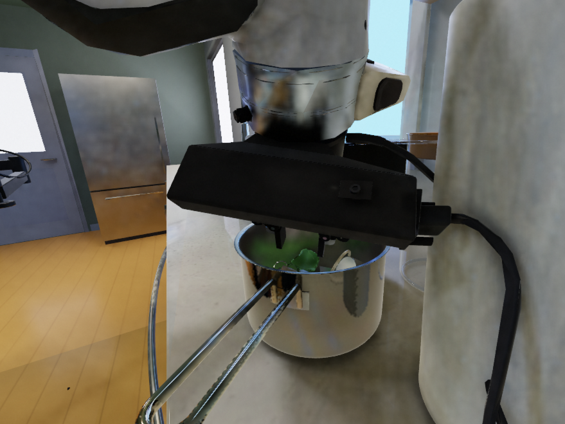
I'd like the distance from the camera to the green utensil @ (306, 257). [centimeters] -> 36 centimeters
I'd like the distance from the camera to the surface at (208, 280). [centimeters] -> 41 centimeters
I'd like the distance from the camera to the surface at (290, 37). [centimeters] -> 13 centimeters
